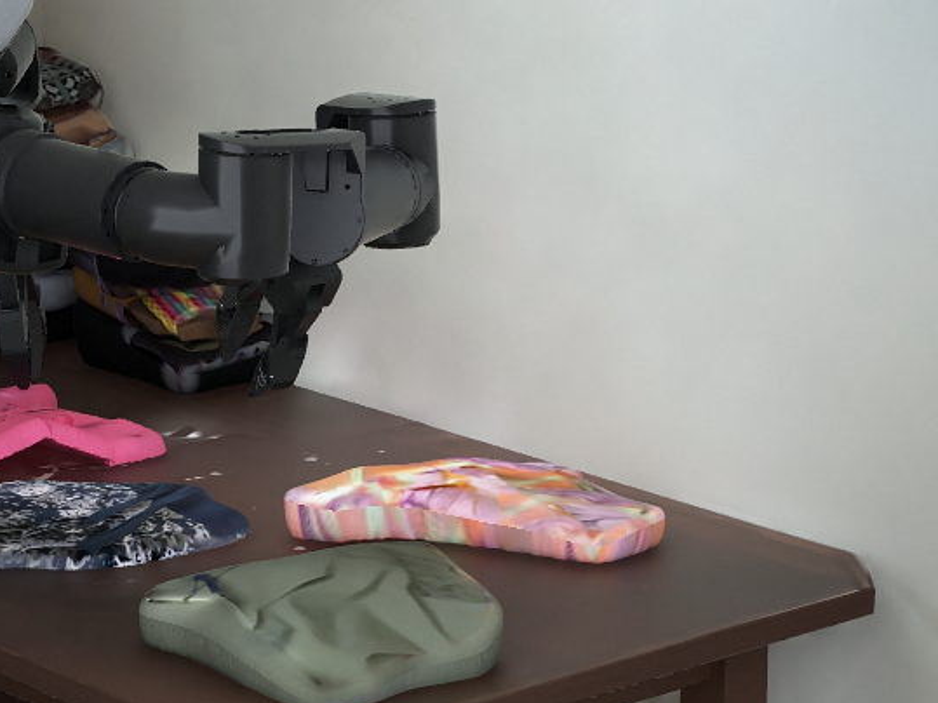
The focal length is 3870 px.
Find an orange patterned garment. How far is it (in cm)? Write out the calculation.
Pixel: (510, 515)
Opposite edges: (288, 490), (664, 520)
Apparent span = √((664 − 288)² + (520 − 490)²) = 377 px
True span ≈ 37.2 cm
Distance = focal length × true span ÷ apparent span = 3870 × 37.2 ÷ 377 = 381.9 cm
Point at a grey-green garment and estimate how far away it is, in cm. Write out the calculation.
Pixel: (340, 658)
Opposite edges: (181, 655), (497, 600)
Apparent span = √((497 − 181)² + (655 − 600)²) = 321 px
True span ≈ 28.9 cm
Distance = focal length × true span ÷ apparent span = 3870 × 28.9 ÷ 321 = 348.4 cm
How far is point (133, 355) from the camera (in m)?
4.427
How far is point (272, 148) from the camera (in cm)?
310.8
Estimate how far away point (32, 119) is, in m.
3.325
